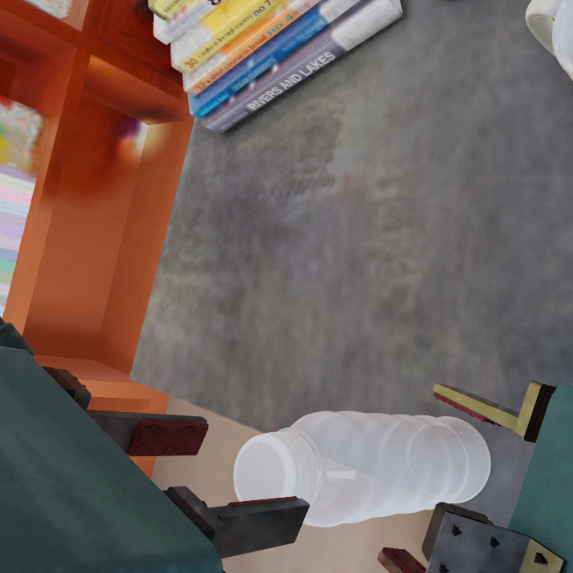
Query: How distant is the orange book located at <278, 17> from the point at <258, 406>?
Result: 35.6cm
Query: Please compute the straight-line distance between the translucent water bottle located at <382, 484> and the point at <94, 554>.
Result: 19.2cm
Query: how far the grey book located at <331, 46> from the point at <526, 300>
Result: 29.9cm
Query: From the camera, how far is the orange book located at <278, 17>?
Result: 56.0cm
Query: Which is nearest the camera out of the grey book located at <331, 46> and the translucent water bottle located at <382, 484>?
Result: the translucent water bottle
Query: What distance separates the point at <10, 526> from the camera?
Result: 14.2cm
Query: How far into the scene is the point at <187, 465>, counting from the camera?
Result: 171.0cm
Query: Estimate the depth separation of the point at <465, 3> relative to the point at <163, 439>.
Result: 21.4cm
